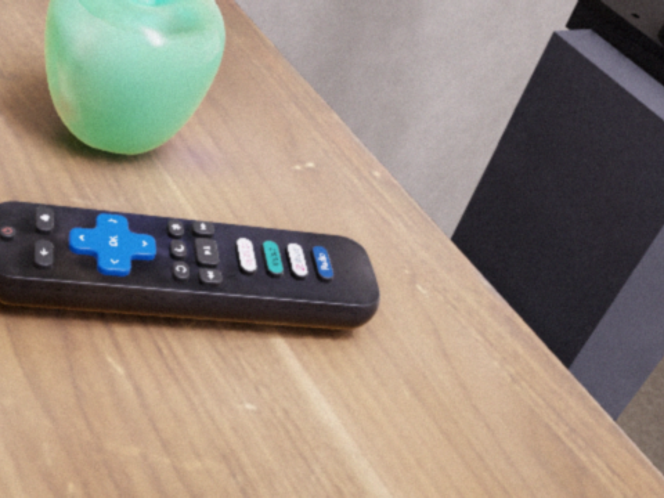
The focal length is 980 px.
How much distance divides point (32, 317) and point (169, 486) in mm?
78

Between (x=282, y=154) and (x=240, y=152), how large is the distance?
0.021m

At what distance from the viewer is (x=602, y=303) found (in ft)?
2.178

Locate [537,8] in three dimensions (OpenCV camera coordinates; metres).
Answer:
(0.282, -0.329, 1.353)

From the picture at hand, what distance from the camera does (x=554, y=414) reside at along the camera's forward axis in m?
0.370

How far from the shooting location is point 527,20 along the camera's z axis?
1358mm

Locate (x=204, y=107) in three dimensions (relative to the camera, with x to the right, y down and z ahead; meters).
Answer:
(-0.060, -0.066, 0.457)

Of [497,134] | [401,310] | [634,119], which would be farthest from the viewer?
[497,134]

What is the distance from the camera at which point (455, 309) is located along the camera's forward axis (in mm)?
400

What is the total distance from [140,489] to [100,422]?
27 millimetres

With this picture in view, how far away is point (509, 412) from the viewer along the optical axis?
363 millimetres

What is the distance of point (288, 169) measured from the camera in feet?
1.440

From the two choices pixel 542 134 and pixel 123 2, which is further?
pixel 542 134

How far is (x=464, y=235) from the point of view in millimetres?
759

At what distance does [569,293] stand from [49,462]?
1.542 feet

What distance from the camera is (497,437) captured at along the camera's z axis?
0.351 meters

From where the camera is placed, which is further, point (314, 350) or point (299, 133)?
point (299, 133)
